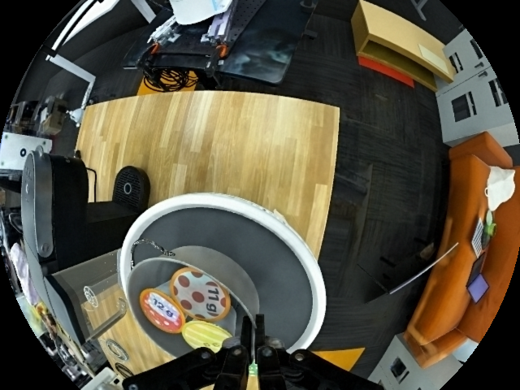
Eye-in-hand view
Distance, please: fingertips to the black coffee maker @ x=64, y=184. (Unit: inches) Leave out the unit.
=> 12.6
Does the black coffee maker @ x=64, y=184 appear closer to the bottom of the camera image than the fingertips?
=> no
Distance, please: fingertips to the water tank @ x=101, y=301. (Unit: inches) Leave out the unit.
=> 10.8
